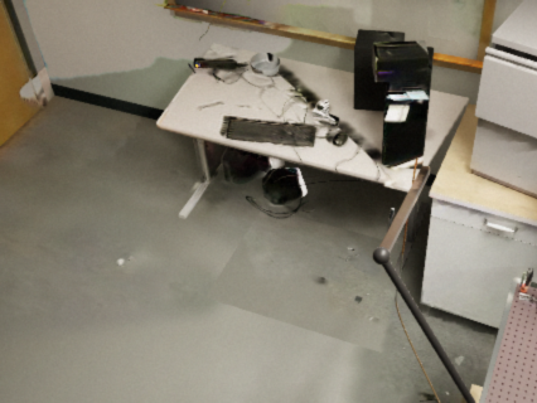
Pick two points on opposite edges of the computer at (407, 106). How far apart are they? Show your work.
Real size ≈ 18.5 cm
Edges: (384, 104), (428, 108)
Size in pixels = √((428 − 384)² + (108 − 104)²) = 44 px
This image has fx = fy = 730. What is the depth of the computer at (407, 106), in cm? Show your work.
Depth = focal length × real size ÷ size in pixels = 730 × 18.5 ÷ 44 = 306.9 cm
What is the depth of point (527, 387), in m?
2.30
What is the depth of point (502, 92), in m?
2.65
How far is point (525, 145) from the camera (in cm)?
279.5
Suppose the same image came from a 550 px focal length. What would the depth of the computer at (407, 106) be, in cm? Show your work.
Depth = focal length × real size ÷ size in pixels = 550 × 18.5 ÷ 44 = 231.2 cm
